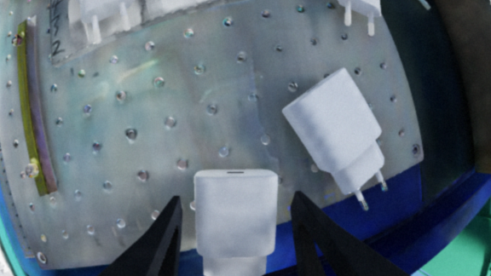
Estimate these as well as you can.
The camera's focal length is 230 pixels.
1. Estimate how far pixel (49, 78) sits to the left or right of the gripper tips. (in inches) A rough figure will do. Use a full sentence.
The lateral shift required before the jaws line up with pixel (49, 78) is 5 in to the left.
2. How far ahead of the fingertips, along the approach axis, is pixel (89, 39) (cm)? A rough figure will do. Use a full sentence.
Ignoring sideways offset, pixel (89, 39) is ahead of the fingertips along the gripper's pointing direction by 6 cm.
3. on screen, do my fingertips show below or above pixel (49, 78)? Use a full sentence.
The fingertips appear below pixel (49, 78) in the camera image.
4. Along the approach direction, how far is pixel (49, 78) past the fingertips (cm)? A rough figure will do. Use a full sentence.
The gripper's remaining advance to be level with pixel (49, 78) is 6 cm.
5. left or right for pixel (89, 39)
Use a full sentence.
Relative to the end effector, pixel (89, 39) falls on the left.
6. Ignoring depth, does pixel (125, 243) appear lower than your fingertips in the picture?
Yes.
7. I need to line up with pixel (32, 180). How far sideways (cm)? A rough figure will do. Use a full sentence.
The left/right gap between the gripper fingers and pixel (32, 180) measures 15 cm to the left.
